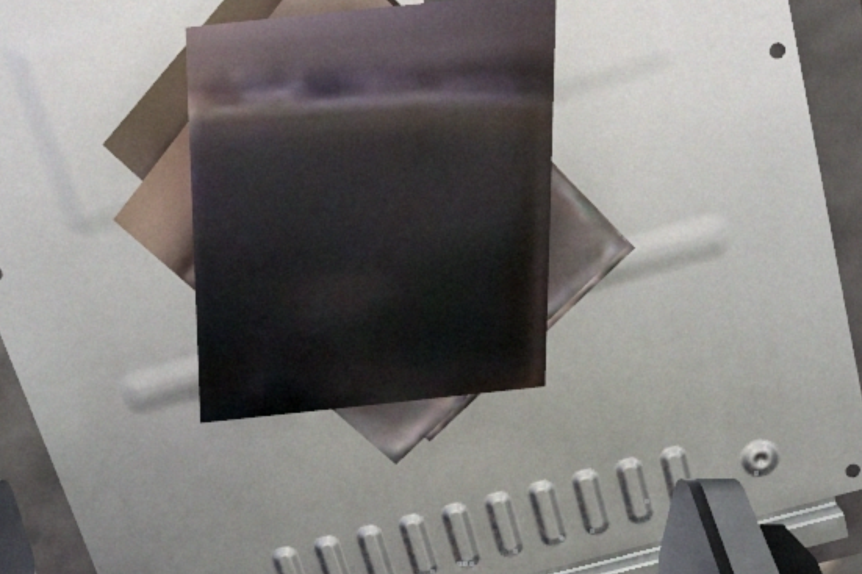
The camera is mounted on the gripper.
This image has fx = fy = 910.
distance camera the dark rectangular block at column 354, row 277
186 mm.
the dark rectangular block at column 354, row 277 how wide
72 mm.
